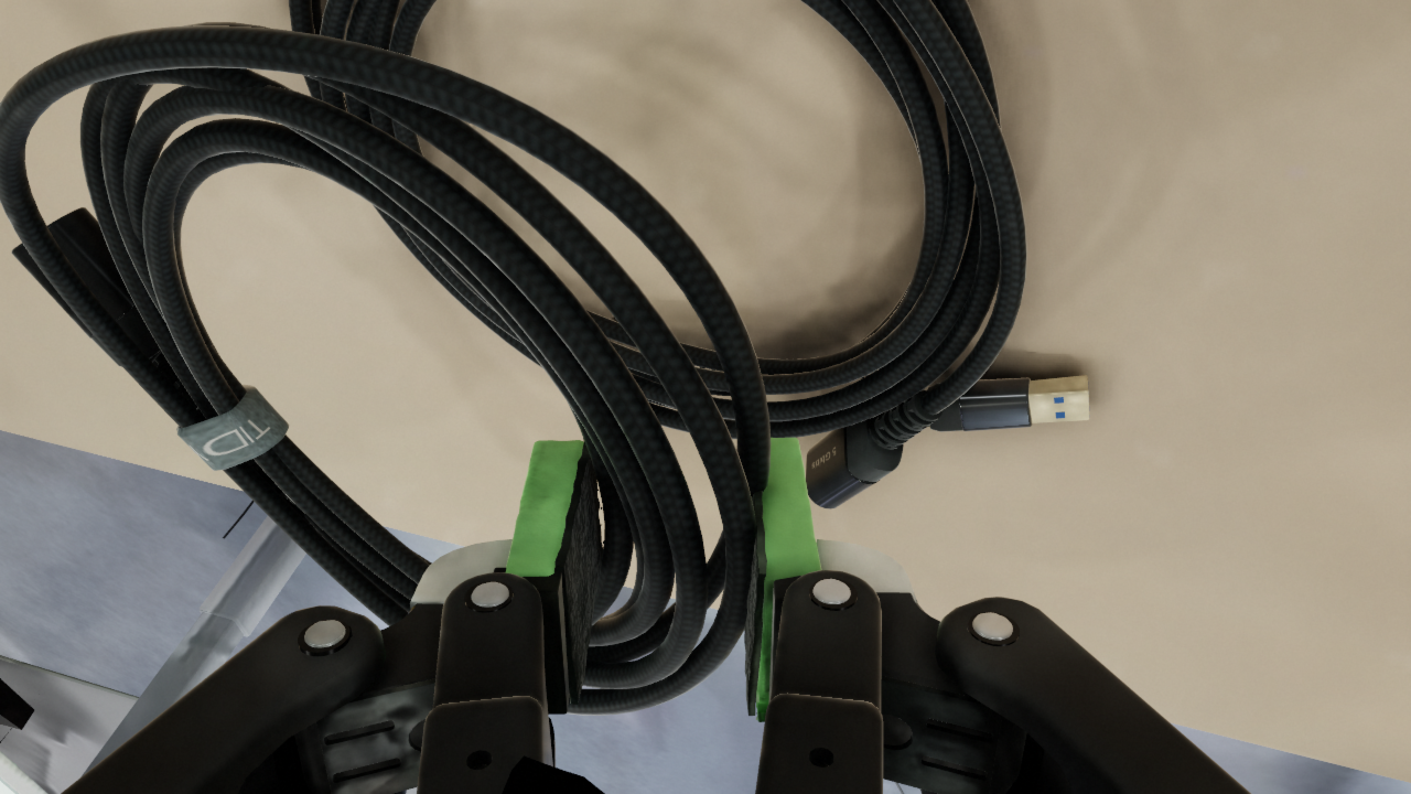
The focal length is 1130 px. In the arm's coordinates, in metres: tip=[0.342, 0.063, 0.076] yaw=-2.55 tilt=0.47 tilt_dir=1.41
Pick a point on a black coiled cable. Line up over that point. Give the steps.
Black coiled cable: pixel (943, 300)
Spot straight below the gripper: (812, 182)
Gap right in the picture ≈ 0.032 m
Gap up in the picture ≈ -0.007 m
Picture right, in the arm's axes = (cos(yaw), sin(yaw)) = (cos(-2.55), sin(-2.55)) = (-0.830, -0.558)
Picture up, in the arm's axes = (-sin(yaw), cos(yaw)) = (0.558, -0.830)
Move = gap right * picture right + gap up * picture up = 0.032 * (-0.830, -0.558) + (-0.007) * (0.558, -0.830) = (-0.030, -0.012) m
Goal = tip + move = (0.342, 0.063) + (-0.030, -0.012) = (0.312, 0.051) m
Length of the move = sqrt((-0.030)^2 + (-0.012)^2) = 0.032 m
Lined up before the move (within 0.02 m)? 0.032 >= 0.02, so no
